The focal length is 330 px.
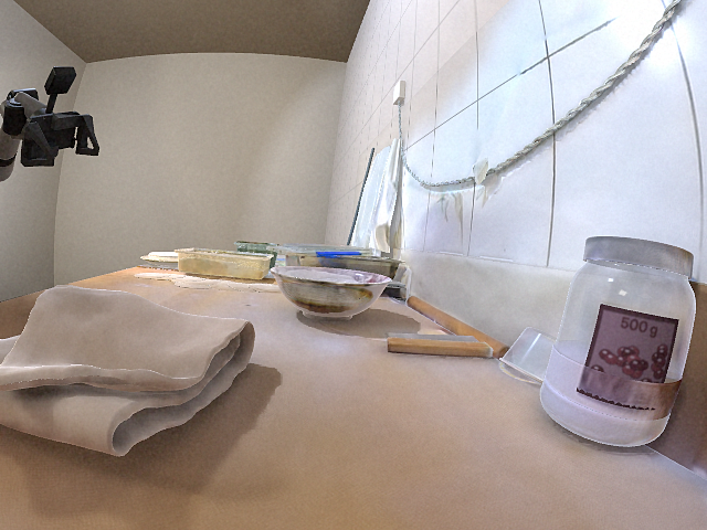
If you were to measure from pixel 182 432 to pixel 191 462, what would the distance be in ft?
0.116

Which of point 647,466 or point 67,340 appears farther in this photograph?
point 67,340

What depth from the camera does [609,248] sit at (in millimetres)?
211

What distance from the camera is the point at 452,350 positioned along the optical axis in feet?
1.373

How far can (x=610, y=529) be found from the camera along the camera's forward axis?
101mm

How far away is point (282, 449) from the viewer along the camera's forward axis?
0.194 metres

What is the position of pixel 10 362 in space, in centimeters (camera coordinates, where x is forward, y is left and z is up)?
(13.0, 23.7, -6.8)

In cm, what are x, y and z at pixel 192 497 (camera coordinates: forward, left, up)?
(13.2, 8.7, -12.6)

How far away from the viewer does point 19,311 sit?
313mm

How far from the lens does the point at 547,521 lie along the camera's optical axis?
0.122m

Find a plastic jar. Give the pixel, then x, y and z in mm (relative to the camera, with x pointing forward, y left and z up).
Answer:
(612,354), at (188, -196, -68)

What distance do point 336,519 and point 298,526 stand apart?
0.80 inches

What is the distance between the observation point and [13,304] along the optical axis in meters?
0.334

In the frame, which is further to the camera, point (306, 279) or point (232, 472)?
point (306, 279)

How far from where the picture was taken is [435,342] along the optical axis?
437 millimetres

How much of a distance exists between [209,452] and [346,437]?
0.325ft

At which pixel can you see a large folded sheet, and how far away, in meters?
(81, 359), 0.186 meters

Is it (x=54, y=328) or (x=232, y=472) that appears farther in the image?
(x=54, y=328)

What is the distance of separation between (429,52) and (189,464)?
1252 millimetres
